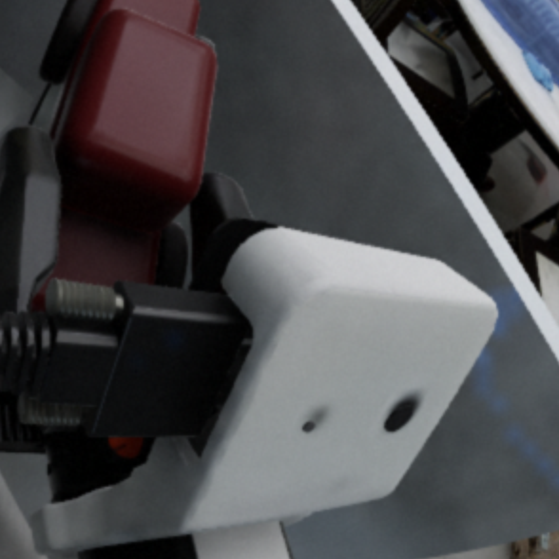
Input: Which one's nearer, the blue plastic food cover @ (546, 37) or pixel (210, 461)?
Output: pixel (210, 461)
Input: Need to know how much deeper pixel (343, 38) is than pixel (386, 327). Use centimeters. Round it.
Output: roughly 18cm
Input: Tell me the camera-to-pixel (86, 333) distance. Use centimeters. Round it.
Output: roughly 7cm
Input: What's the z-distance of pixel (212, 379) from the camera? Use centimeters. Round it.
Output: roughly 8cm
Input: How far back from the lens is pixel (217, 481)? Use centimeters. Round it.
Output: roughly 8cm
